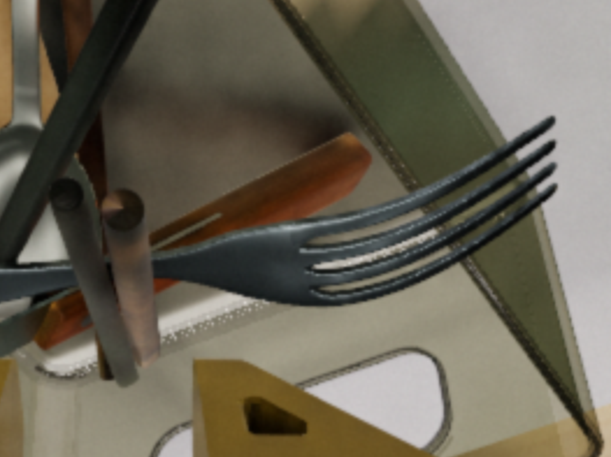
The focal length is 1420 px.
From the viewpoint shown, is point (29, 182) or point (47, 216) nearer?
point (29, 182)

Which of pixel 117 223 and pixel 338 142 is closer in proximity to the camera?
pixel 117 223

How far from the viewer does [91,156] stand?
0.330 m

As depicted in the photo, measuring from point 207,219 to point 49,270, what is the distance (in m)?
0.064

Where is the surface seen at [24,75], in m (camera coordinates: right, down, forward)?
(-0.059, -0.032, 0.294)

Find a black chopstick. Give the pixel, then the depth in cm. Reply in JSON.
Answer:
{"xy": [112, 28], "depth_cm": 20.6}

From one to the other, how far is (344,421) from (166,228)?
17.7 centimetres

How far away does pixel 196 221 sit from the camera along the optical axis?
0.985 feet

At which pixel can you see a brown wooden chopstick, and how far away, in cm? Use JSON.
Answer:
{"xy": [133, 249], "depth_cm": 16.5}

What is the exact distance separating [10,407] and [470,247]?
0.428 feet

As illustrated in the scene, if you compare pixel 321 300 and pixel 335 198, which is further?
pixel 335 198

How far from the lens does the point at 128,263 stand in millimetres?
176

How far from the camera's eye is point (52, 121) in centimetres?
22.1

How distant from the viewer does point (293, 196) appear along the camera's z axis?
1.042 ft

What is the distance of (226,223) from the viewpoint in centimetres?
30.3

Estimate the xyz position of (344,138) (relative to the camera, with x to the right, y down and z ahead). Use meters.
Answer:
(0.009, -0.021, 0.336)

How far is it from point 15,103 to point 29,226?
70 millimetres

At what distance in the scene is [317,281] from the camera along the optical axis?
24.0cm

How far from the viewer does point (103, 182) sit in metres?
0.337
